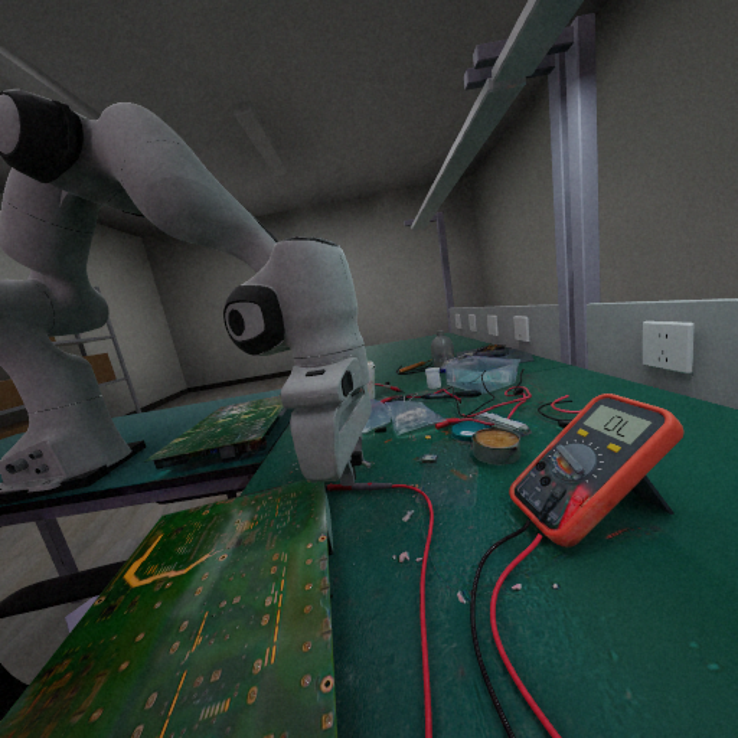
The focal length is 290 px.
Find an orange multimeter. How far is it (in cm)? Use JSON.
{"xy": [601, 459], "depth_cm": 26.7}
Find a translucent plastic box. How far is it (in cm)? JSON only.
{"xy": [495, 374], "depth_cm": 70.6}
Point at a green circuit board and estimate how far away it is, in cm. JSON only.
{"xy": [212, 437], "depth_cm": 60.5}
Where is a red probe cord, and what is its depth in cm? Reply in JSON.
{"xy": [525, 552], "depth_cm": 24.7}
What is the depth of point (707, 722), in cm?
15.1
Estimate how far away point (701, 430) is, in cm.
40.1
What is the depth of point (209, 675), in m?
0.177
